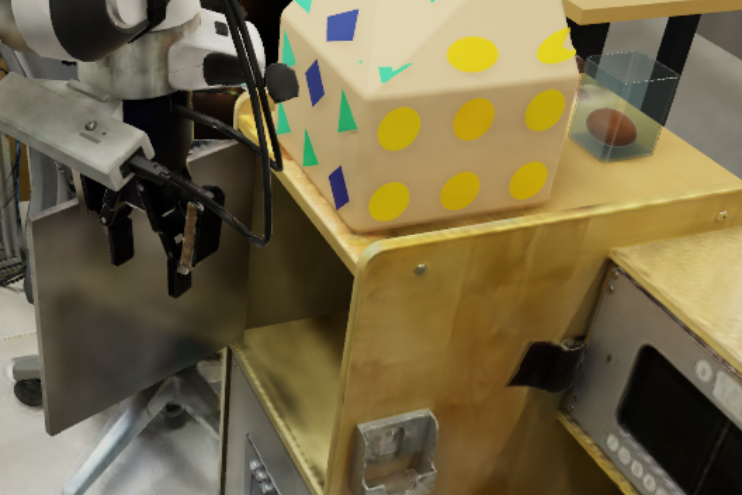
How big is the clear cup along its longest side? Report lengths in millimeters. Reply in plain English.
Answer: In real life, the clear cup is about 109 mm long.
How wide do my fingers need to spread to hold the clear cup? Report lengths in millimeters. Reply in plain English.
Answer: From the image, the width of the clear cup is estimated at 77 mm.
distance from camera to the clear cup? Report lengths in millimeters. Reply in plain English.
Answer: The z-distance from the camera to the clear cup is 878 mm.
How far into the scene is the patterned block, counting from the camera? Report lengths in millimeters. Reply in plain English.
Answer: The depth of the patterned block is 754 mm.
